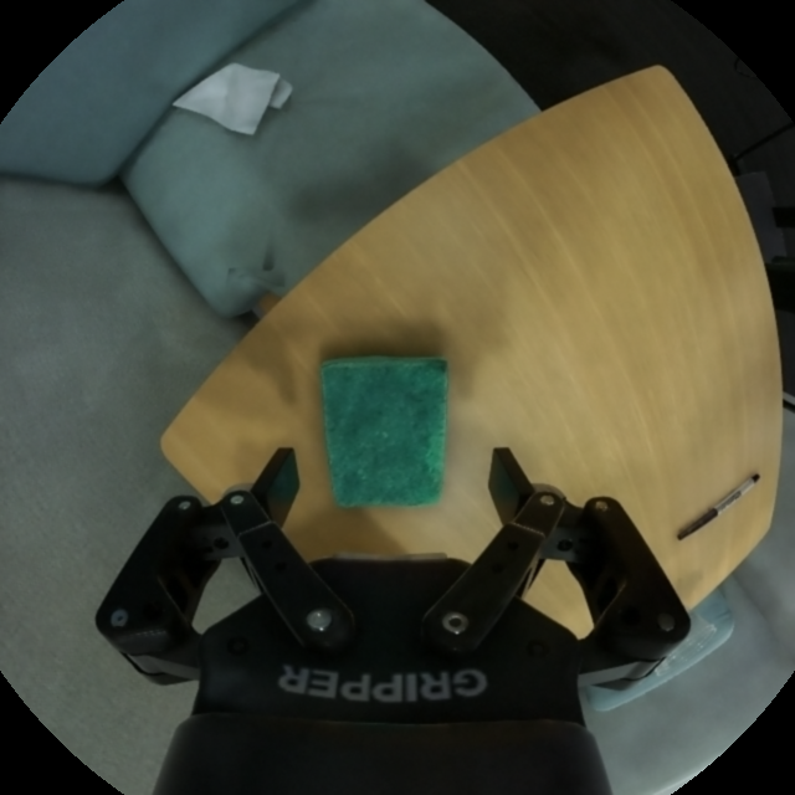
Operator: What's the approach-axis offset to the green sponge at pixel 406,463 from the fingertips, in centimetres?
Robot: 1.0 cm
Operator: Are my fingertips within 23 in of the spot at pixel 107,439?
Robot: yep
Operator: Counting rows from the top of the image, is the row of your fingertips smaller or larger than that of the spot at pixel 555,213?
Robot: larger
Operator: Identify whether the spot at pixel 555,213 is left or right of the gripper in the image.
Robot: right
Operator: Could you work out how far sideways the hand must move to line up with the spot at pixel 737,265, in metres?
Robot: right: 0.271 m
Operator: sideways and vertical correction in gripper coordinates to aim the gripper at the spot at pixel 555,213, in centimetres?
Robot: right: 8.7 cm, then up: 12.1 cm
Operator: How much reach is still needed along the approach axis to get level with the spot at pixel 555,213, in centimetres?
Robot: 3.3 cm
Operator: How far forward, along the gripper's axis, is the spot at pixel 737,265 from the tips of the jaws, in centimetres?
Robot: 3.8 cm
